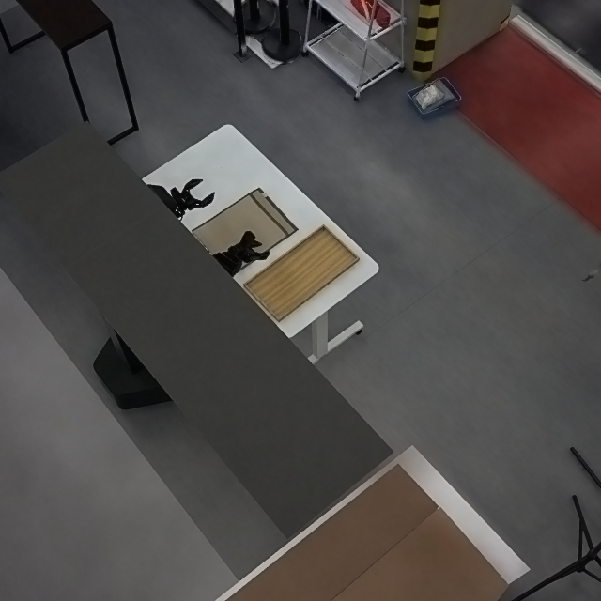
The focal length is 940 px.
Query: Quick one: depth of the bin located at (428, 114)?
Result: 5.93 m
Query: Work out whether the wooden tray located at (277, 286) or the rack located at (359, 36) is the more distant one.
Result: The rack
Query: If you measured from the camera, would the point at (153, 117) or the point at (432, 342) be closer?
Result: The point at (432, 342)
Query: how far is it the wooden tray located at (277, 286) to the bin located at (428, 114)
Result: 2.07 m
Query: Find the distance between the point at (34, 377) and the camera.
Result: 5.12 m
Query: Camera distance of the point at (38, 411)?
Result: 5.02 m
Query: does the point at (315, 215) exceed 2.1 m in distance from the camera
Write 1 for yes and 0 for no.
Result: 1
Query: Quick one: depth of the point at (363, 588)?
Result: 4.52 m
